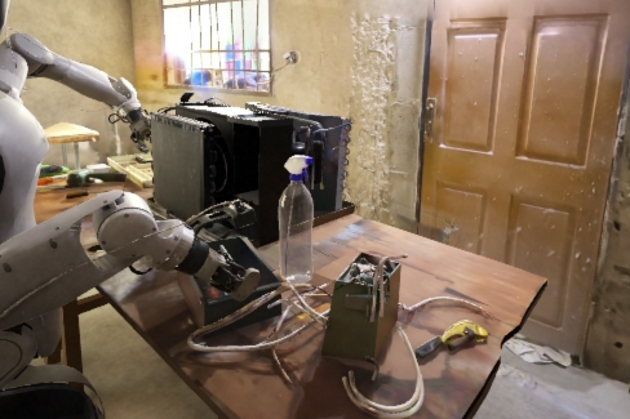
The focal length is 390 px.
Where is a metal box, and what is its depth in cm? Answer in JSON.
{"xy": [349, 324], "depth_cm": 68.2}
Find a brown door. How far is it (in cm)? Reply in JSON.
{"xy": [517, 108], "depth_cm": 177.6}
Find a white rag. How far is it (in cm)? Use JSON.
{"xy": [537, 352], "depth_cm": 180.5}
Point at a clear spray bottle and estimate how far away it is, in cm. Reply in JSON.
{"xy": [301, 248], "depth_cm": 89.5}
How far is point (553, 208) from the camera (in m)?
1.746
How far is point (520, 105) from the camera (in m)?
1.764
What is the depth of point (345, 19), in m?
2.286
